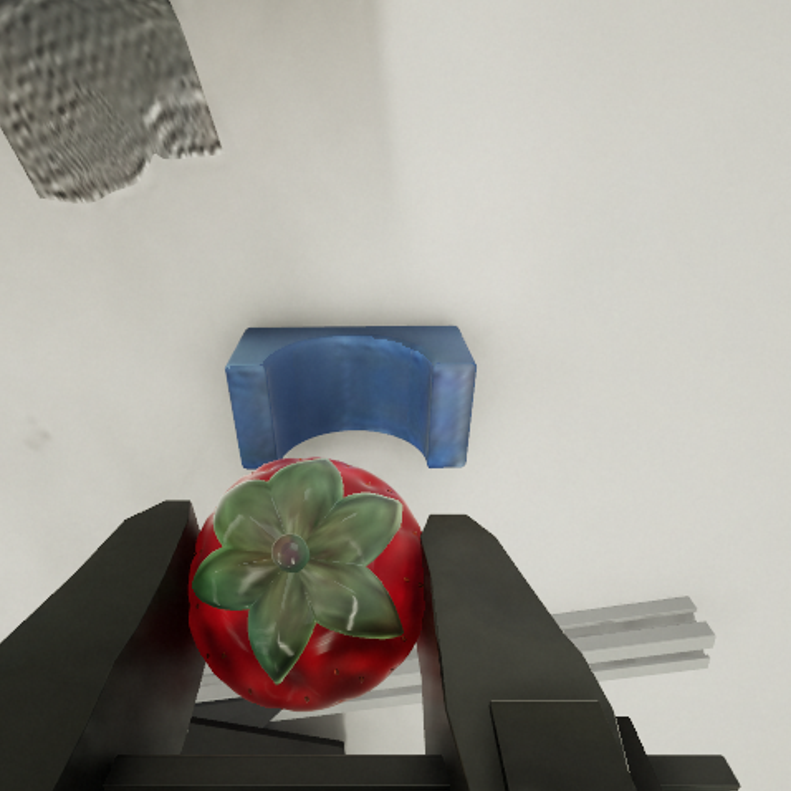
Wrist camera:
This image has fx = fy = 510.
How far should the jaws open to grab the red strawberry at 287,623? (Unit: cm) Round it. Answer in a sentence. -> From the image, the width of the red strawberry at 287,623 is estimated at 3 cm.
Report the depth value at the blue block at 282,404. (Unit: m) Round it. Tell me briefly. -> The blue block at 282,404 sits 0.13 m from the camera.
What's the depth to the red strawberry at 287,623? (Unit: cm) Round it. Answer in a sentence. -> The distance from the camera to the red strawberry at 287,623 is 7 cm.
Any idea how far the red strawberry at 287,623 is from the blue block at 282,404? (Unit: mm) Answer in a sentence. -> The blue block at 282,404 lies at a distance from the red strawberry at 287,623 of about 76 mm.
